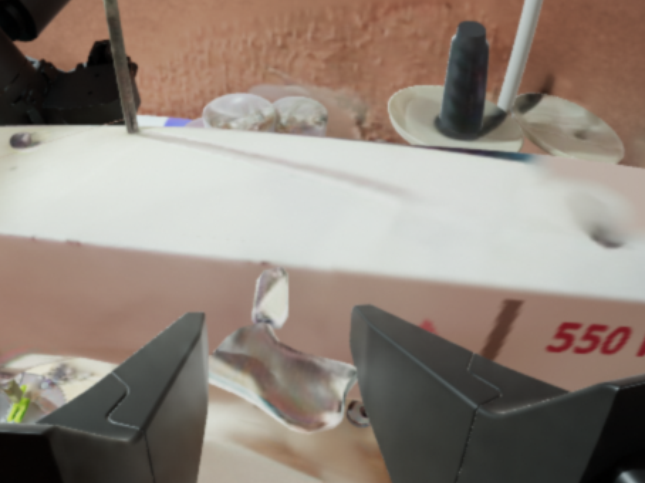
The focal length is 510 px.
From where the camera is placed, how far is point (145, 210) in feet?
0.519

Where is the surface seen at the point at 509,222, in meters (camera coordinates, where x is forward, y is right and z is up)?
(0.173, 0.066, 0.007)

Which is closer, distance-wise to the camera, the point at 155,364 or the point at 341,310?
the point at 155,364

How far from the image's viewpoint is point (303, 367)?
10.4 cm

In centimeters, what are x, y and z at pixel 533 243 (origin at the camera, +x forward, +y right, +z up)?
(16.7, 7.3, 0.0)

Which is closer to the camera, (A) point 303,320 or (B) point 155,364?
(B) point 155,364

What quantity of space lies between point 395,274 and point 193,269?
0.062m

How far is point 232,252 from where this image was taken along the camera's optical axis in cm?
15.2

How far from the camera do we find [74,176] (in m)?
0.168

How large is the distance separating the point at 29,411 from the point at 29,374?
0.107 ft

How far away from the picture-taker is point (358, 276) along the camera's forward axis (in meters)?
0.154

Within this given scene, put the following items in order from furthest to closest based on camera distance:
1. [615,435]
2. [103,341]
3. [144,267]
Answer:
[103,341]
[144,267]
[615,435]

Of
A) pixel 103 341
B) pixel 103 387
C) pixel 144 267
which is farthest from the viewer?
pixel 103 341

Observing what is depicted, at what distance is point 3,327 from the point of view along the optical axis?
17.2 cm

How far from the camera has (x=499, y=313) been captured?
0.161 meters

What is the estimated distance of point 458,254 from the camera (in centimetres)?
15.9

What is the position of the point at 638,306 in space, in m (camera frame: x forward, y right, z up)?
(0.158, 0.114, -0.021)

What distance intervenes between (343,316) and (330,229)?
0.028 meters

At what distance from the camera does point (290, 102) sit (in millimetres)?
504

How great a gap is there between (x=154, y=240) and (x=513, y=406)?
0.398 ft

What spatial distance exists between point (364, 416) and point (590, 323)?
0.205 metres

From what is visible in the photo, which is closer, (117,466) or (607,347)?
(117,466)
